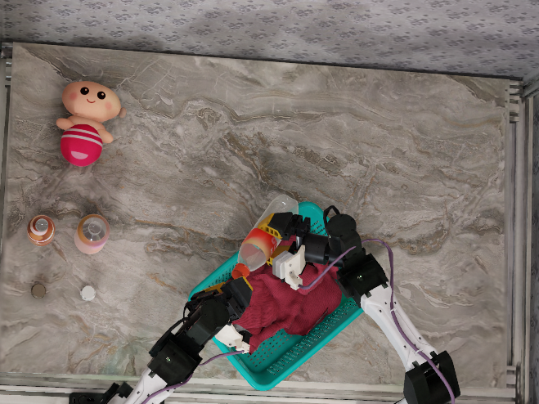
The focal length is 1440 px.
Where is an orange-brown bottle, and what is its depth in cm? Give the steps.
Pixel: (44, 228)
Edges: (26, 231), (54, 231)
Span in pixels = 54 - 26 = 28 px
Actual span ≈ 5.7 cm
Distance from the camera = focal length * actual span / span in pixels = 1440 * 5.7 / 28 = 293.1 cm
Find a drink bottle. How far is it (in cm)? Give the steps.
Pixel: (93, 242)
Edges: (77, 228), (107, 239)
Span in pixels = sqrt((107 - 77)^2 + (239 - 228)^2) = 32 px
Actual span ≈ 6.5 cm
Distance from the camera = focal length * actual span / span in pixels = 1440 * 6.5 / 32 = 292.5 cm
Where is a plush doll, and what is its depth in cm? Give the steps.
Pixel: (87, 114)
Edges: (65, 159), (103, 86)
Span in pixels = sqrt((103 - 65)^2 + (159 - 86)^2) = 82 px
Actual span ≈ 17.4 cm
Distance from the camera = focal length * actual span / span in pixels = 1440 * 17.4 / 82 = 305.6 cm
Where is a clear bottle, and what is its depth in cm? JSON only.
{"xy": [260, 240], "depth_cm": 284.9}
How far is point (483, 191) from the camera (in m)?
3.211
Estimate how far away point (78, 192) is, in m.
3.077
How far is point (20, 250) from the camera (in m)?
3.044
